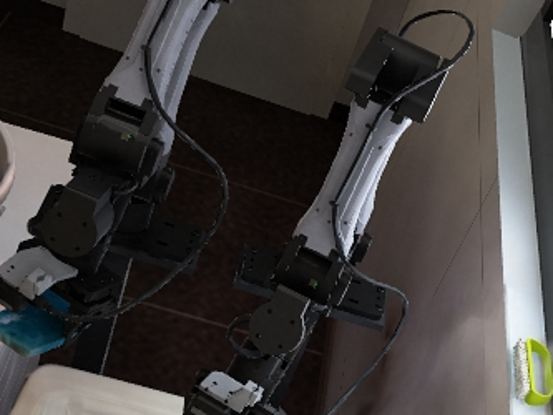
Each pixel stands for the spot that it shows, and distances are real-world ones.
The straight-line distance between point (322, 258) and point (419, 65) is 238 mm.
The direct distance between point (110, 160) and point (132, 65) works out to 102 mm.
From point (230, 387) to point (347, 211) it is 227 mm.
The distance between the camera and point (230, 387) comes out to 1109 mm.
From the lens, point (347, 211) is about 1133 mm away.
